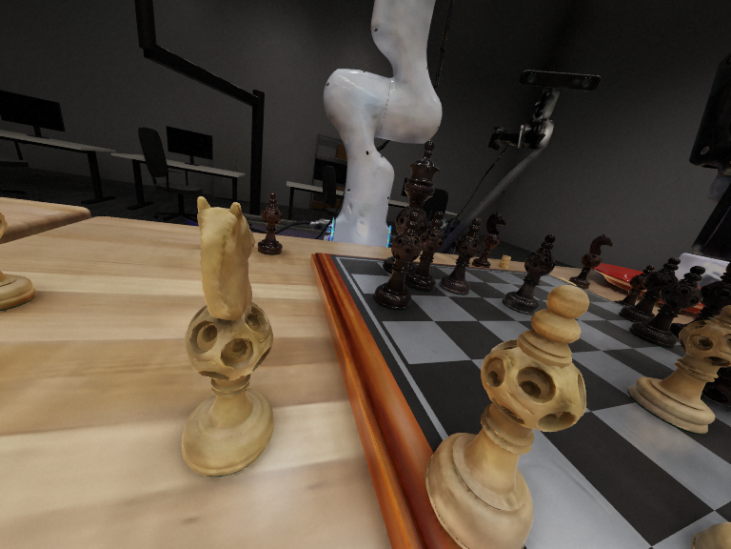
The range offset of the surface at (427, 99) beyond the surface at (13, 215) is twenty-five centimetres.
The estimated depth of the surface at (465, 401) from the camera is eleven centimetres.
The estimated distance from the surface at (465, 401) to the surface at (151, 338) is sixteen centimetres.
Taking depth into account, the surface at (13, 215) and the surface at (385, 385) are forty-one centimetres apart.
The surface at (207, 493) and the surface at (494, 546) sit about eight centimetres from each other.
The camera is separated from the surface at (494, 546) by six centimetres.
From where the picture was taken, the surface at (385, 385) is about eleven centimetres away.
